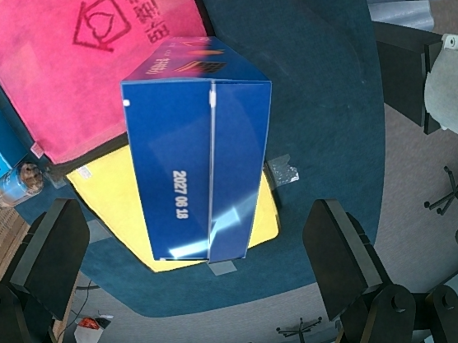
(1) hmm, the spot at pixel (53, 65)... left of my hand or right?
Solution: left
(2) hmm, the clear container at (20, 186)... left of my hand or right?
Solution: left
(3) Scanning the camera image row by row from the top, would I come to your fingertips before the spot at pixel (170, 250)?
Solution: yes
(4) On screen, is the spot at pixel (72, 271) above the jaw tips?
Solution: no
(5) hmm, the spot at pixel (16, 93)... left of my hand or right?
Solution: left
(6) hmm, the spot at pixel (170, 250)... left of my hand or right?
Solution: left
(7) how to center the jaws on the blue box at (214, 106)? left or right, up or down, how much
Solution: 0.6 cm to the right and 3.4 cm up
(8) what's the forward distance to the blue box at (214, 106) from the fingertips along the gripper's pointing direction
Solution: 1.4 cm
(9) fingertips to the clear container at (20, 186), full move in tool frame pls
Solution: 26.8 cm to the left, 13.9 cm down and 17.3 cm forward
